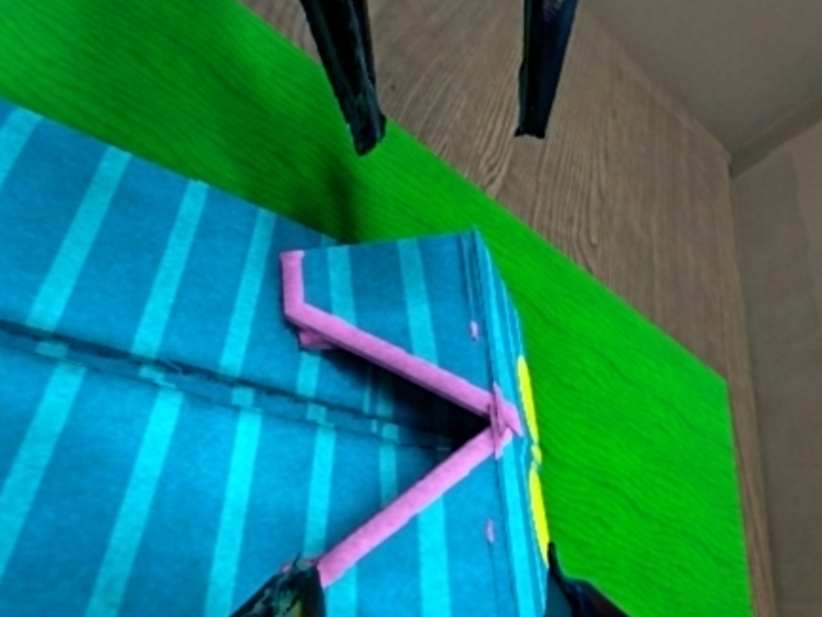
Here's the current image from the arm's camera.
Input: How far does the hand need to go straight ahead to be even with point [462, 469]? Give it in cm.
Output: 7.0 cm.
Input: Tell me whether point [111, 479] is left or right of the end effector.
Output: Left.
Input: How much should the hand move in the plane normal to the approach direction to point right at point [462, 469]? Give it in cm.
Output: 0.9 cm to the right and 1.6 cm down.
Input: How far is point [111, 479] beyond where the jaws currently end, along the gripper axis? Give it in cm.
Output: 5.0 cm.
